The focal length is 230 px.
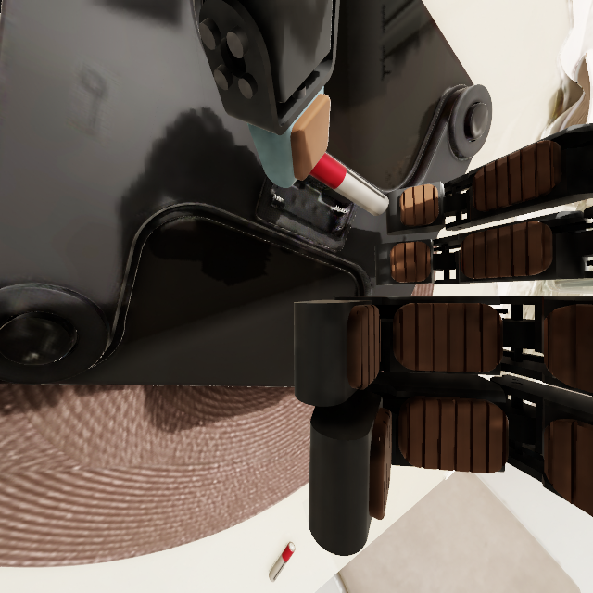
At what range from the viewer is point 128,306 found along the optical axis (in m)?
0.12

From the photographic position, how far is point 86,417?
13.0 cm

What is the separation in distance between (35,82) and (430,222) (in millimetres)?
157

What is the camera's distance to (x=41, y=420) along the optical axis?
12.1 cm

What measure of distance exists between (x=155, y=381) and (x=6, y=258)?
0.09 meters

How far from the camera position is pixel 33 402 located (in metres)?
0.12

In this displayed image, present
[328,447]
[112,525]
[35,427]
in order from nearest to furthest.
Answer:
1. [328,447]
2. [35,427]
3. [112,525]

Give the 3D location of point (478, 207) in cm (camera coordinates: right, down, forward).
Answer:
(7.3, -3.6, 9.1)

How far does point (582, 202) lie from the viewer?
0.34 metres

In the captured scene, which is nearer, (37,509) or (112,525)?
(37,509)

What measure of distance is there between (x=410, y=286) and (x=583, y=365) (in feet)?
0.53

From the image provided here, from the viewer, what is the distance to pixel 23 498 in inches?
5.05

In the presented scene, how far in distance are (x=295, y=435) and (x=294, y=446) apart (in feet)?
0.05

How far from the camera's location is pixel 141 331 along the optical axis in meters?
0.12

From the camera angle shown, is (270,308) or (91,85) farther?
(270,308)

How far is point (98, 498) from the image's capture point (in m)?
0.15

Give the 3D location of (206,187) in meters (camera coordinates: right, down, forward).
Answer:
(-0.043, -0.052, 0.109)

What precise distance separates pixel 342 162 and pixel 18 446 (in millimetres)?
244

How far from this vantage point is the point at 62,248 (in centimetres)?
9.3

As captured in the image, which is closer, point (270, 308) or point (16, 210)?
point (16, 210)

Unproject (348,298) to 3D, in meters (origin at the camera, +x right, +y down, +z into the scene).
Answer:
(0.015, 0.001, 0.066)

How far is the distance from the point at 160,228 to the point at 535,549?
0.95 m

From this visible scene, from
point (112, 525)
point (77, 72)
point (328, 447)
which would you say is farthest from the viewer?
point (112, 525)
